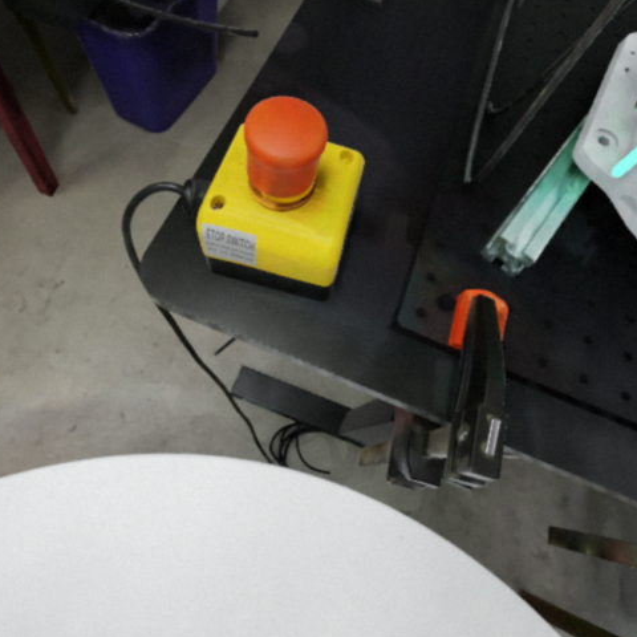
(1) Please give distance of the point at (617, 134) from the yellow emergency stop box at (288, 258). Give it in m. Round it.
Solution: 0.24 m.
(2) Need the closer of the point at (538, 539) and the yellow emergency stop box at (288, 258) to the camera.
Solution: The yellow emergency stop box at (288, 258).
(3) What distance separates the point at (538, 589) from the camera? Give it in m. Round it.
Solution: 1.07 m.
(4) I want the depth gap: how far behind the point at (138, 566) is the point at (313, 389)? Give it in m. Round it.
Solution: 0.77 m.
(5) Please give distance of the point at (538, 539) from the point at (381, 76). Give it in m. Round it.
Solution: 1.14 m.
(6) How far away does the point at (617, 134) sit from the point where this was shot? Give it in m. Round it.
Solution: 0.27 m.
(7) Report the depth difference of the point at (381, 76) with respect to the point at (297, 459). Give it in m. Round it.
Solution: -0.73 m.
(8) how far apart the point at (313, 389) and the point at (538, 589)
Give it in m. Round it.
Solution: 0.67 m.
